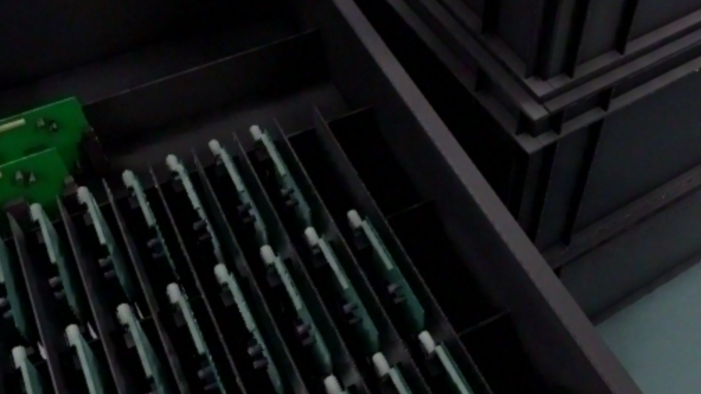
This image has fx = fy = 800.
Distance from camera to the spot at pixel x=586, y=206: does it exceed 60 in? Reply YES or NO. NO
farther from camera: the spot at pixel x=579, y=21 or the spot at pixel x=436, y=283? the spot at pixel x=436, y=283
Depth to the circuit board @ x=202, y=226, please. 26.1 in
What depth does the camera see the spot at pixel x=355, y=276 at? 25.4 in
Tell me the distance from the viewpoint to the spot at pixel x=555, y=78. 25.3 in
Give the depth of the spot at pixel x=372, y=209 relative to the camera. 26.4 in
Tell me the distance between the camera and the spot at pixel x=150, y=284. 28.8 in
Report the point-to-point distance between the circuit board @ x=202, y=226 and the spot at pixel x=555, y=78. 12.3 in
